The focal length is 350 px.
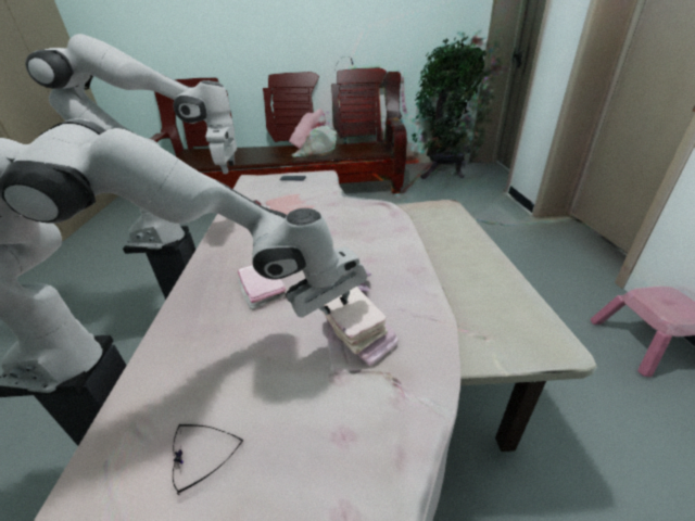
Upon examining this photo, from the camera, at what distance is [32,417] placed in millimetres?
1365

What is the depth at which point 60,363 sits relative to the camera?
2.749 feet

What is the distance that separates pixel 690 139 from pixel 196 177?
191.5 cm

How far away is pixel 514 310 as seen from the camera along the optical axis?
3.431 ft

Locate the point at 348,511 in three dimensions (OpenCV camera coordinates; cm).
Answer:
(0.1, 45.2, 62.2)

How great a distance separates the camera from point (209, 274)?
1.26m

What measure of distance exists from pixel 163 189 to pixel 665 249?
2047mm

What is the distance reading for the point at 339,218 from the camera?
1.59 m

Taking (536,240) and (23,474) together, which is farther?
(536,240)

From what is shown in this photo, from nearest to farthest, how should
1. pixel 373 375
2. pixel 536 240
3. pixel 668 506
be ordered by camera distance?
pixel 373 375 → pixel 668 506 → pixel 536 240

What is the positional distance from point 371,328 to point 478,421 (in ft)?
2.33

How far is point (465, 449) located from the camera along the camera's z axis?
46.62 inches

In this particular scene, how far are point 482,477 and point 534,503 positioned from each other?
0.498ft

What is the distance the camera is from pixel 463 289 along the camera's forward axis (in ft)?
3.74

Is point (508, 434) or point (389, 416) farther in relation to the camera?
point (508, 434)

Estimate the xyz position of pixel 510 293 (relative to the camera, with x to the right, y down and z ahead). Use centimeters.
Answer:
(52.6, 10.7, 111.3)

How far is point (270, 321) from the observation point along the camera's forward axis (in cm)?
103.8
